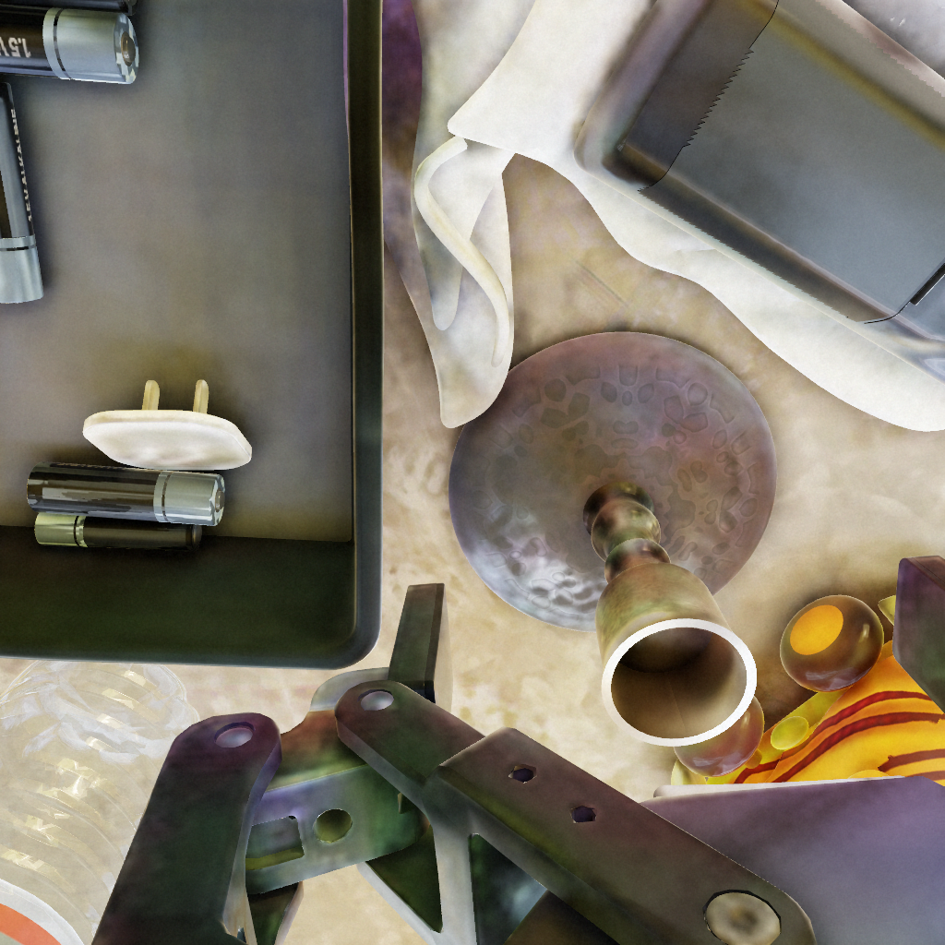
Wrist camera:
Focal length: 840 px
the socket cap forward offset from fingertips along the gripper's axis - 0.045 metres
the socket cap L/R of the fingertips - left
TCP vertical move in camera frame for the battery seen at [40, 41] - up
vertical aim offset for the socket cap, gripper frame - 0.020 metres up
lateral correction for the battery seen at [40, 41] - left
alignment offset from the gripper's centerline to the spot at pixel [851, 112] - 0.034 metres to the right, then 0.092 metres up
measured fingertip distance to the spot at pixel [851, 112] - 0.099 metres
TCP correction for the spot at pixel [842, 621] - 0.067 metres to the right, then 0.037 metres down
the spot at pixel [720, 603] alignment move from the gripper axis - 0.039 metres to the right, then 0.042 metres down
